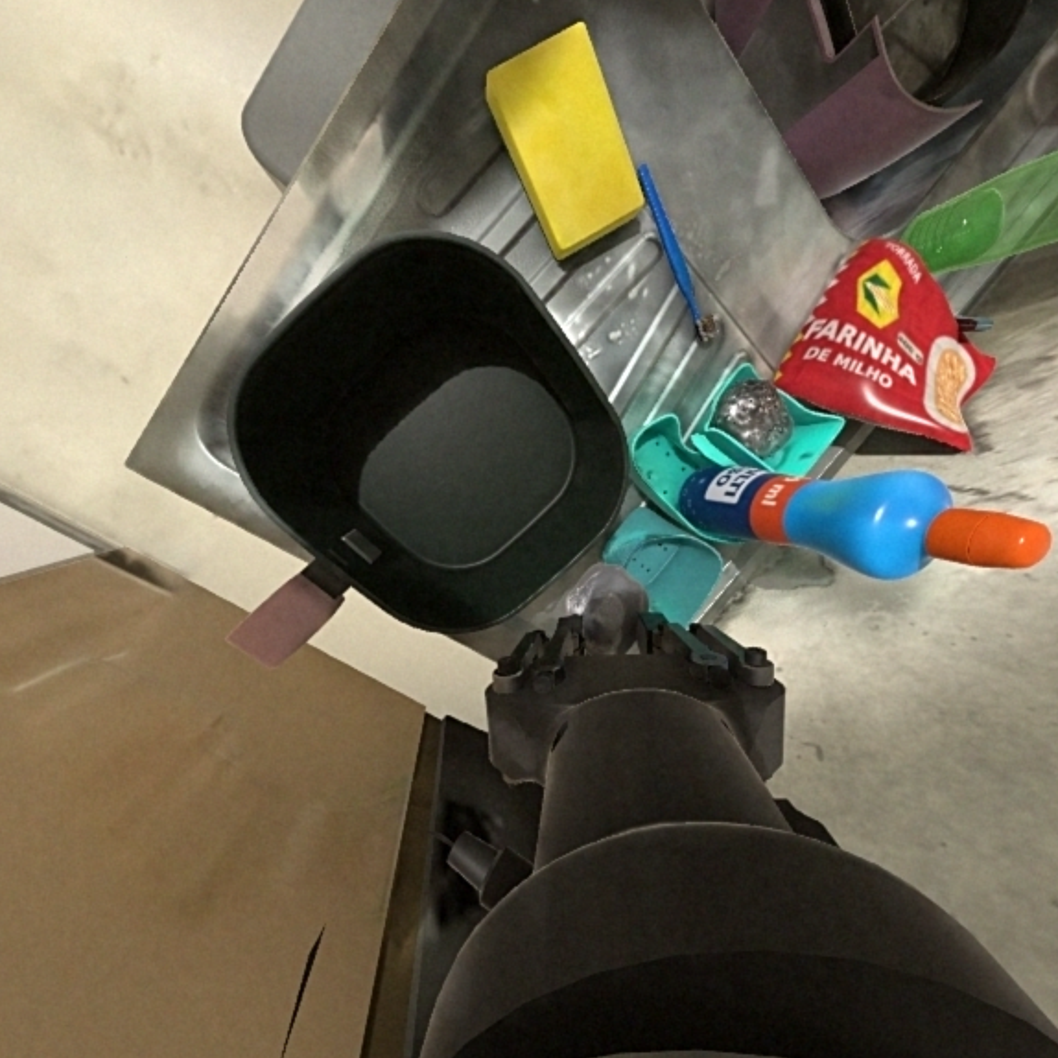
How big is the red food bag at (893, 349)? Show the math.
True span ≈ 16.9 cm
Edge pixels: (869, 423), (923, 263)
Apparent span = sqrt((923 - 869)^2 + (423 - 263)^2) = 169 px
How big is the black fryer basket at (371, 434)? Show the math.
True span ≈ 23.8 cm
Edge pixels: (235, 468), (609, 400)
Apparent span = sqrt((609 - 235)^2 + (468 - 400)^2) = 380 px
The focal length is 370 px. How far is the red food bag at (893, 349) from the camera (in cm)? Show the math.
Distance = focal length * true span / apparent span = 370 * 16.9 / 169 = 37.0 cm
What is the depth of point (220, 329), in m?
0.28
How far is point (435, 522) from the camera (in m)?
0.36
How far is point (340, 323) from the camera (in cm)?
23.0
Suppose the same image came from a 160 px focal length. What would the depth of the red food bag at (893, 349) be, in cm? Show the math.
Distance = focal length * true span / apparent span = 160 * 16.9 / 169 = 16.0 cm
